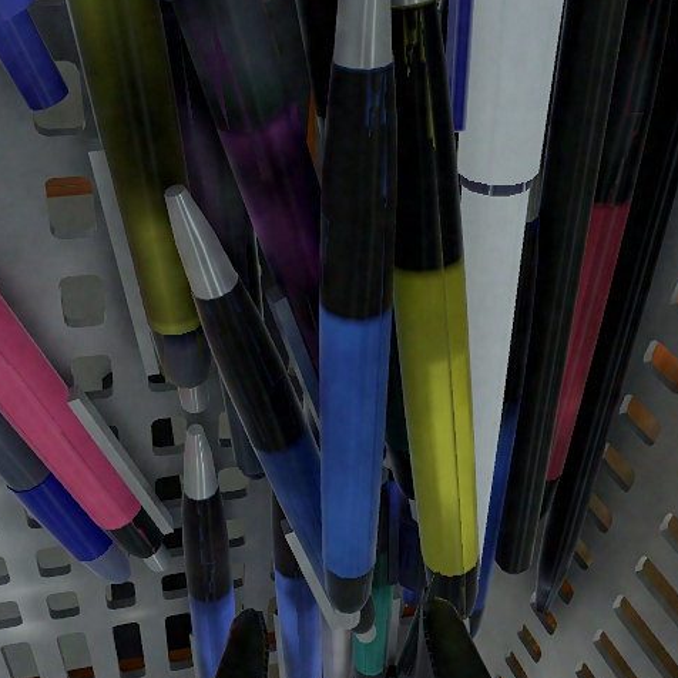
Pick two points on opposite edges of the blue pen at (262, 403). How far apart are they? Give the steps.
Actual size ≈ 1.0 cm
Edges: (237, 414), (294, 391)
Apparent size = √((294 − 237)² + (414 − 391)²) = 61 px
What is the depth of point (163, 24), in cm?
9.9
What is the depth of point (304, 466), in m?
0.142
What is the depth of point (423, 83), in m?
0.098
